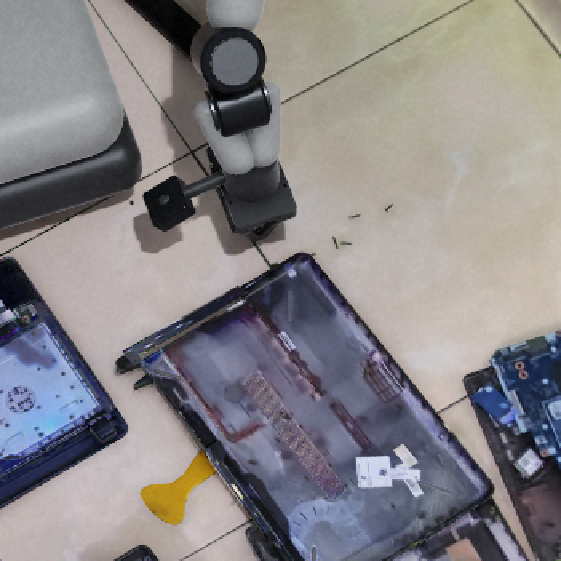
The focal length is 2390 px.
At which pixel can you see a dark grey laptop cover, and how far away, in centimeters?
(330, 403), 239.8 centimeters

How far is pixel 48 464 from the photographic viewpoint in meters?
2.381

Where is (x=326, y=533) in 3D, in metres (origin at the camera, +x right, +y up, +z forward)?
(0.045, -0.247, 2.326)

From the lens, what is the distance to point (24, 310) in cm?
244.8

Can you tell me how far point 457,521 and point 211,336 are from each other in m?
0.321

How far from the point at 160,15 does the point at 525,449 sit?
2.094 feet

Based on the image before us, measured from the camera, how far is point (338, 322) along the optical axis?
244.4cm

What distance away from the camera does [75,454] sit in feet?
7.828

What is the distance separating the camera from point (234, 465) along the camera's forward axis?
7.745 ft

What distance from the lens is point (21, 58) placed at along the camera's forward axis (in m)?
2.381

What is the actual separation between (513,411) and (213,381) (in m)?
0.304

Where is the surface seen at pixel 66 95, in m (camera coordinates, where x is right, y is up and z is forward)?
(-0.211, 0.183, 2.360)

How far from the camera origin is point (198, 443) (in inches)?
93.29

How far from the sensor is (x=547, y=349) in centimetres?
242.0
